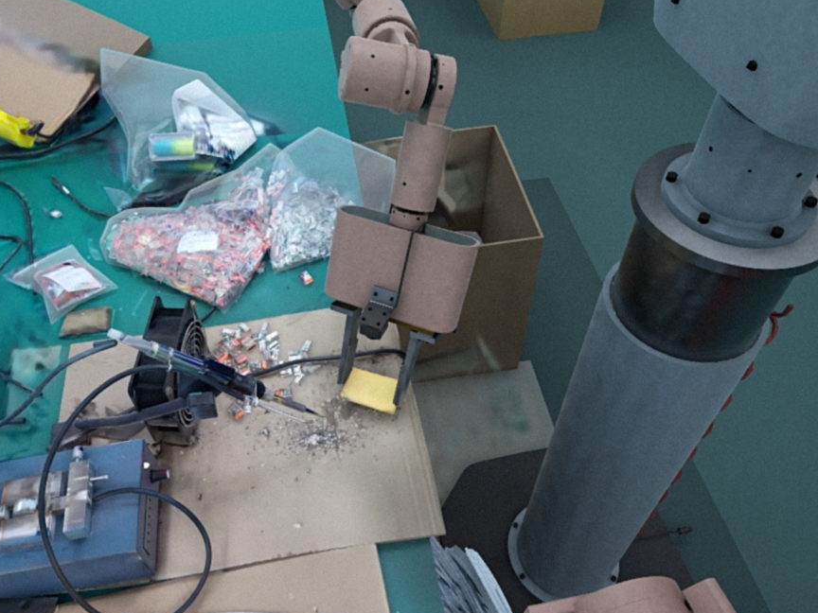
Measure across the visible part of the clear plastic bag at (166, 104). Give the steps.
Physical span ≈ 18.1 cm
Edges: (118, 121), (221, 87)
Span in the image = √((221 − 118)² + (121 − 87)²) = 108 px
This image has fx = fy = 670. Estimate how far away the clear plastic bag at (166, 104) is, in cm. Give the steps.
Depth = focal length × physical span / span in the image = 670 × 18.1 / 108 = 112.3 cm
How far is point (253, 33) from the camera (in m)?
1.39
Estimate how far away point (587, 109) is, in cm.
242.9
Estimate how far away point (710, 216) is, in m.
0.62
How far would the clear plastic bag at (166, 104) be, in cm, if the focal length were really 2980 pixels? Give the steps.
Depth = focal length × physical span / span in the image = 2980 × 18.1 / 108 = 499.4 cm
